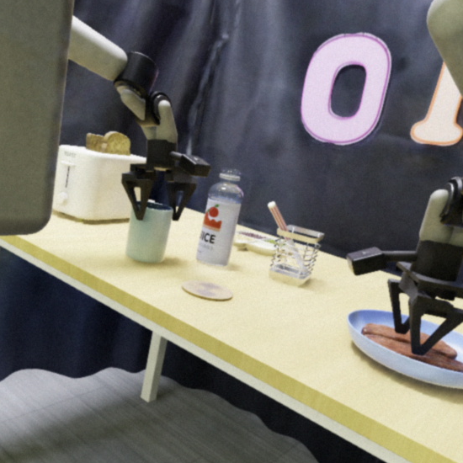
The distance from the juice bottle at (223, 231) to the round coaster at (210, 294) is 8.4 in.
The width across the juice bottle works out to 2.6 in.
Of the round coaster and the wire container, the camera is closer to the round coaster.
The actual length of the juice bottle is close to 7.7 in.
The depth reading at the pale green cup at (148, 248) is 36.2 in.
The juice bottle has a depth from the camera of 38.2 in.
